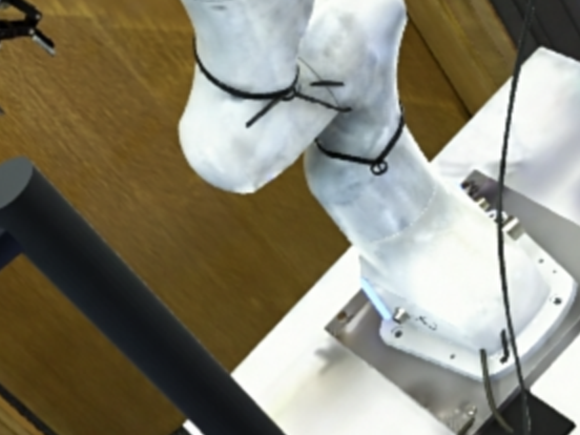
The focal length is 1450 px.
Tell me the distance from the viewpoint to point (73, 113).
224 centimetres
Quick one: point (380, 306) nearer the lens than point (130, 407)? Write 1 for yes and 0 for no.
1
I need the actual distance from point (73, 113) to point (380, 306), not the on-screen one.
87 centimetres
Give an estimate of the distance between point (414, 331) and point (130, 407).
117 centimetres
